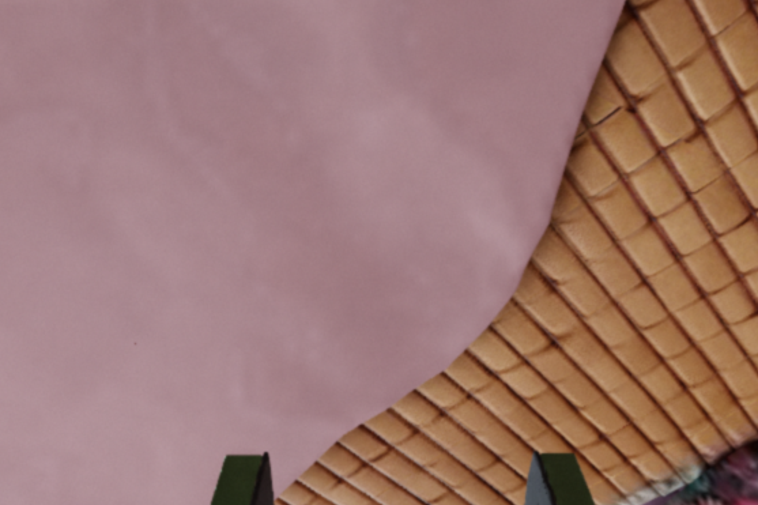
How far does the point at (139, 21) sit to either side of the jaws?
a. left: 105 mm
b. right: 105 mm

a. left: 105 mm

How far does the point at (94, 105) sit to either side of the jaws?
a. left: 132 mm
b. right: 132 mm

a. left: 132 mm

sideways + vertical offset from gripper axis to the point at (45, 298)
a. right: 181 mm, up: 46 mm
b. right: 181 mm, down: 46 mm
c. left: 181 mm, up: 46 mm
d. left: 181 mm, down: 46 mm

d. left: 181 mm, down: 46 mm

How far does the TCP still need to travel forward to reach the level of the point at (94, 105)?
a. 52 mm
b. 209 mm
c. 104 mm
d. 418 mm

b. 209 mm

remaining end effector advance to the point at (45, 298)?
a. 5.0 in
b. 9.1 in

b. 9.1 in

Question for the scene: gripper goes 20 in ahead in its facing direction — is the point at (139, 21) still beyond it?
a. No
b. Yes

a. No

